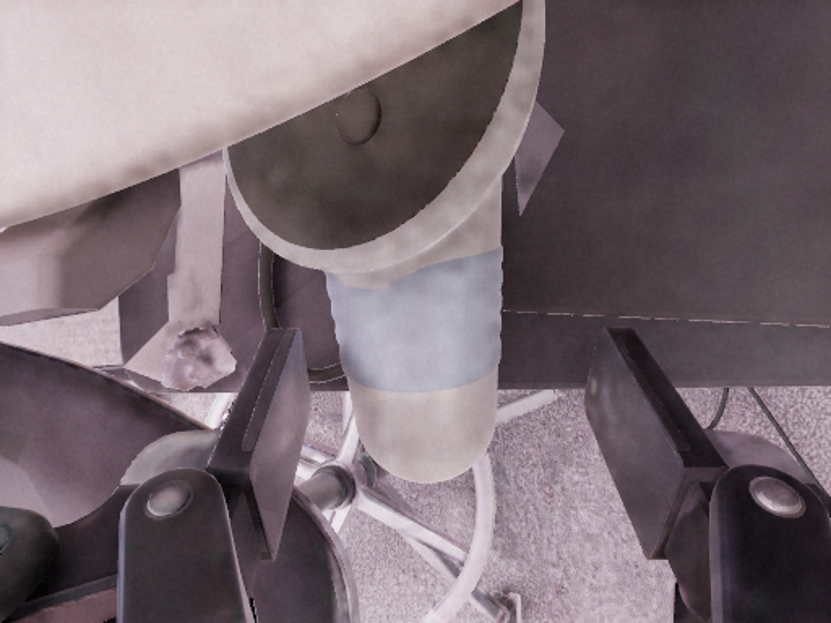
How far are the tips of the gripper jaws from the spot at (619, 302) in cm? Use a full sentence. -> The gap from the gripper tips to the spot at (619, 302) is around 5.6 cm.
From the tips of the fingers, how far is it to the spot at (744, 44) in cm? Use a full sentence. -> The gap from the gripper tips to the spot at (744, 44) is around 10.9 cm.
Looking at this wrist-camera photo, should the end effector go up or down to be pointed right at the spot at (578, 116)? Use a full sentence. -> Seen from the hand camera, aiming at the spot at (578, 116) calls for a shift up.
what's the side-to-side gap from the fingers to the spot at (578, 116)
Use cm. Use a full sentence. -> Lining my fingers up with the spot at (578, 116) takes a sideways move of 3.8 cm to the right.
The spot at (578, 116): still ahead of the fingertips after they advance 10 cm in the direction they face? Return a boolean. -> false
